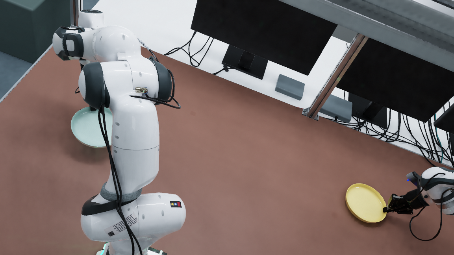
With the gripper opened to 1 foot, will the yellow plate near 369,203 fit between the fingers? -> yes
